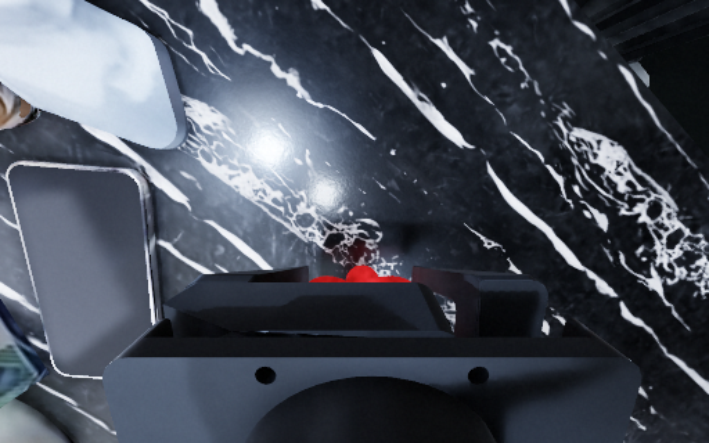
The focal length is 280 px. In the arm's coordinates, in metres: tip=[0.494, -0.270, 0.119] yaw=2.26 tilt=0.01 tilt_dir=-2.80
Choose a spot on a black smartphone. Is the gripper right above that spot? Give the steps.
Black smartphone: at (86, 324)
Going straight down, the gripper lands at: (359, 262)
Error right in the image ≈ -0.175 m
Error up in the image ≈ -0.039 m
Image right, in the arm's axes = (cos(yaw), sin(yaw)) = (cos(2.26), sin(2.26)) = (-0.636, 0.772)
Image up, in the arm's axes = (-sin(yaw), cos(yaw)) = (-0.772, -0.636)
Move = error right × image right + error up × image up = -0.175 × (-0.636, 0.772) + (-0.039) × (-0.772, -0.636) = (0.141, -0.110) m
Target = tip + move = (0.494, -0.270) + (0.141, -0.110) = (0.635, -0.380) m
Length of the move = √(0.141² + (-0.110)²) = 0.179 m
Lined up (within 0.02 m)? 0.179 ≥ 0.02, so no
